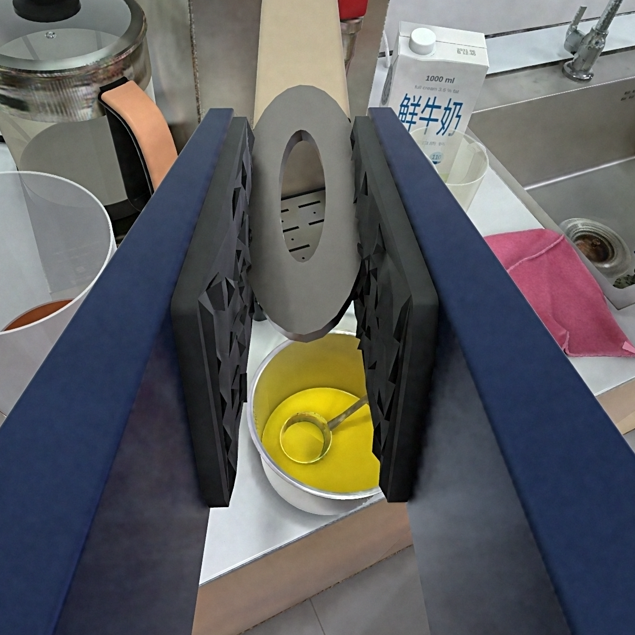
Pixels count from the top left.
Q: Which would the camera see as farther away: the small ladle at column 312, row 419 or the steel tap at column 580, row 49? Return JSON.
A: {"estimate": "steel tap"}
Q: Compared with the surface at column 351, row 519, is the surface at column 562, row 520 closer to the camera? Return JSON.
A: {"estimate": true}
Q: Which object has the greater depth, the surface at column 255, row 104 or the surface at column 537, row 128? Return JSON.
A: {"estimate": "surface at column 537, row 128"}
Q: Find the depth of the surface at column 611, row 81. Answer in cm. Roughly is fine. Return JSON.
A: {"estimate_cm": 92}
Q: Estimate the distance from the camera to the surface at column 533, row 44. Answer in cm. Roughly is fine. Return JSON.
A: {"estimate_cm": 95}
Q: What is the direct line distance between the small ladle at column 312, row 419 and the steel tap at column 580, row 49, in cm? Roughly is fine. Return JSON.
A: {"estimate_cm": 78}
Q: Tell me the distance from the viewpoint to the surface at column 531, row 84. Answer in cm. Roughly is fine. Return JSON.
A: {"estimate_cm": 89}
